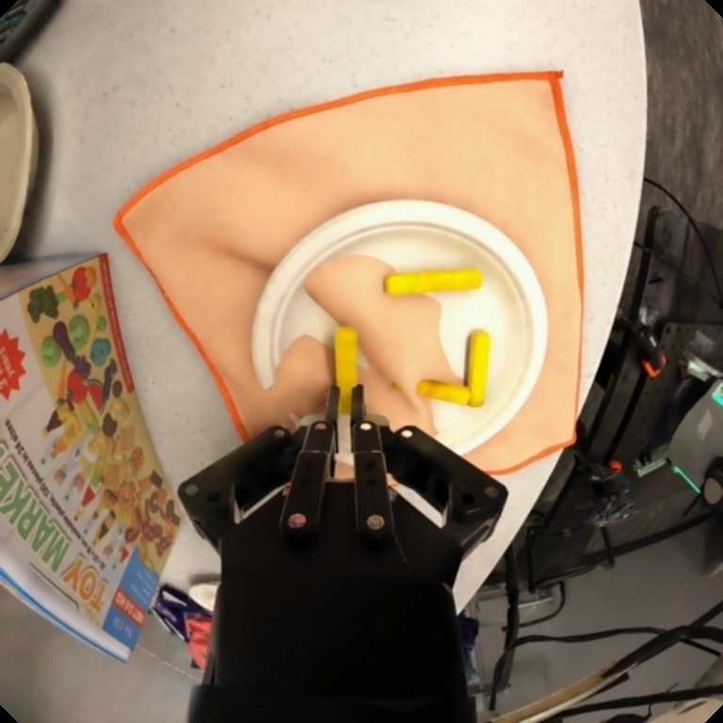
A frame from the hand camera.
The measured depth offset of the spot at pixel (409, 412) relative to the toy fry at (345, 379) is four centimetres.
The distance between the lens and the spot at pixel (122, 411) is twenty-one centimetres.
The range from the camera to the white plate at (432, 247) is eighteen centimetres.
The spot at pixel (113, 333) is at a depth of twenty centimetres.
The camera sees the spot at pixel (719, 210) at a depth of eighty-three centimetres.
